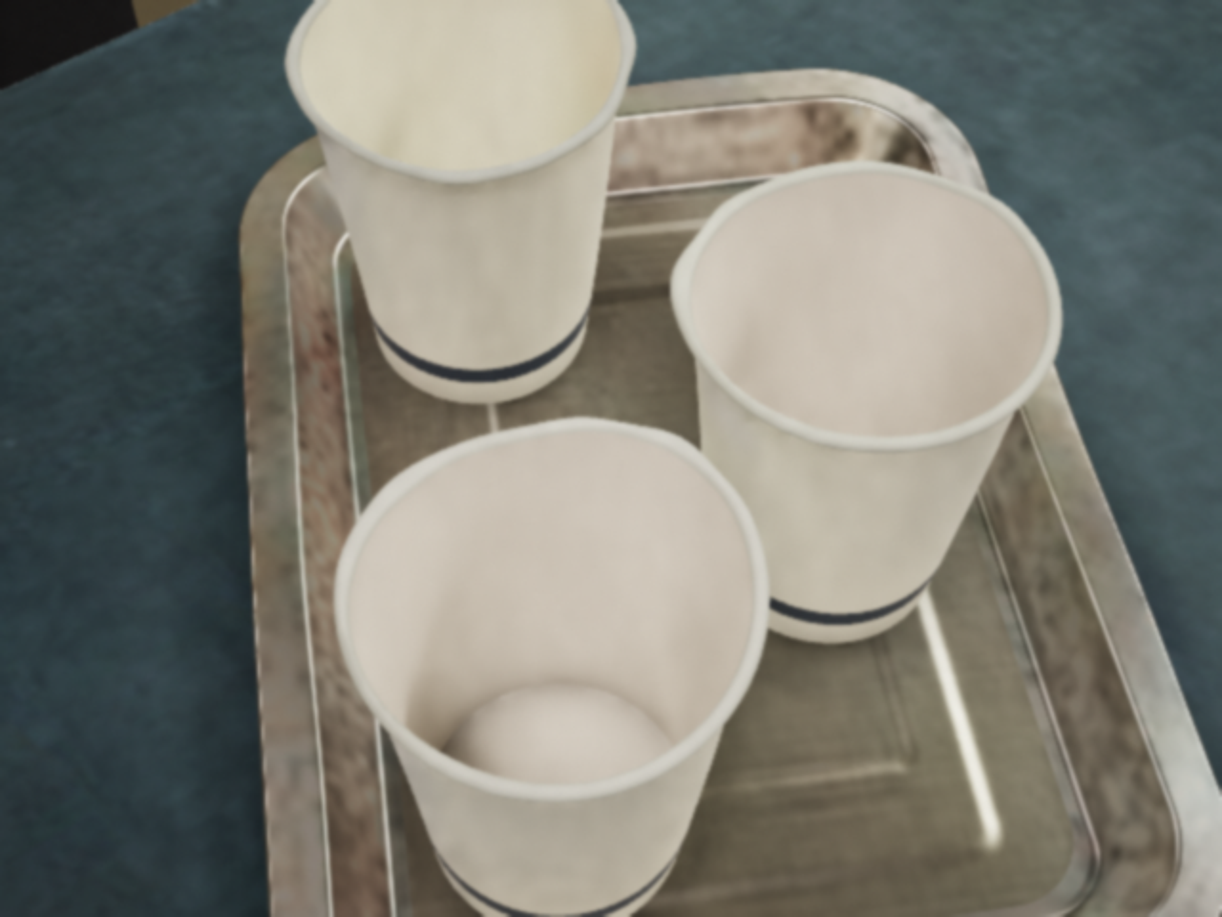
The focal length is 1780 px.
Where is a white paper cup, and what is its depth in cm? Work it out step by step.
Pixel: (883, 333)
Edge pixels: (838, 162), (924, 591)
Apparent span = sqrt((924 - 838)**2 + (591 - 162)**2) = 438 px
Actual span ~ 9.4 cm
Distance = focal length * actual span / apparent span = 1780 * 9.4 / 438 = 38.2 cm
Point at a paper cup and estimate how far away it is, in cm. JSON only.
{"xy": [480, 102], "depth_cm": 43.3}
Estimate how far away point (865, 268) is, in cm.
38.5
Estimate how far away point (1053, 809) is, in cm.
37.6
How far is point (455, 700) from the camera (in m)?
0.370
